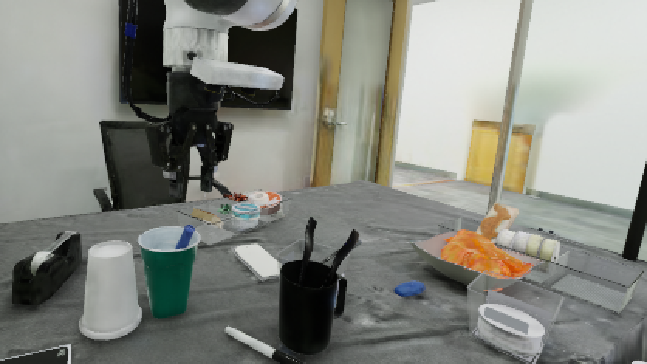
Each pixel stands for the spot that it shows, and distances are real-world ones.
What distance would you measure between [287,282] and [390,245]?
1.658 feet

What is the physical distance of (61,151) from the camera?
65.78 inches

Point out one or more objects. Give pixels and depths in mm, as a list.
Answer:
- black tape dispenser (28, 276): 492 mm
- white cup (121, 305): 460 mm
- black mug (297, 332): 498 mm
- green cup (174, 285): 509 mm
- clear square box (525, 333): 582 mm

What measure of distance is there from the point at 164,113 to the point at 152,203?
71.0 centimetres

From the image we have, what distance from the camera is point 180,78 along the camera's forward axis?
411mm

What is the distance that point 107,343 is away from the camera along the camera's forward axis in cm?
44.9

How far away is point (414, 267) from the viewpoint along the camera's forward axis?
2.788 ft

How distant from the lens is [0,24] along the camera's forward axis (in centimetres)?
134.3

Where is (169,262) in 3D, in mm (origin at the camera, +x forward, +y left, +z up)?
(488, 240, -119)

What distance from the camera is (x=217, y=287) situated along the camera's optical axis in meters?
0.634

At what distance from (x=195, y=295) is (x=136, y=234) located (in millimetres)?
312

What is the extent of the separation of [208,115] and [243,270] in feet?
1.206

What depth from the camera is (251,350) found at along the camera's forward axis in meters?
0.499

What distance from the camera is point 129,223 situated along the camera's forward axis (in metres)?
0.842

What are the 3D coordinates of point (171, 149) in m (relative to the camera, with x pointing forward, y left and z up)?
(0.444, 0.221, 0.045)
